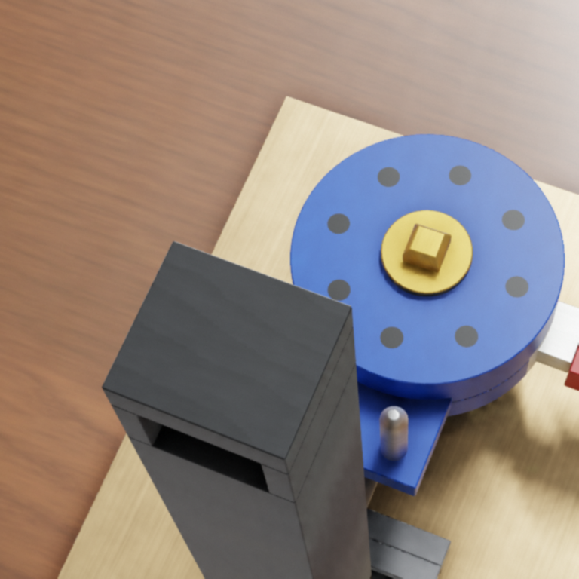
Question: How far away does the spot at pixel [215, 405] sit from the point where this was shot in mm? Digits only.
Answer: 229

Question: Compare the depth of the spot at pixel [497, 286] and the black post near [240, 427]; which is closer to the camera?
Answer: black post near [240, 427]

Question: What's the camera depth reading for the spot at pixel [217, 555] in mm? Digits only.
Answer: 320

Question: How much more distant from the viewpoint is the spot at pixel [424, 283] than the spot at pixel [113, 402] in mm? Digits only.
Answer: 166

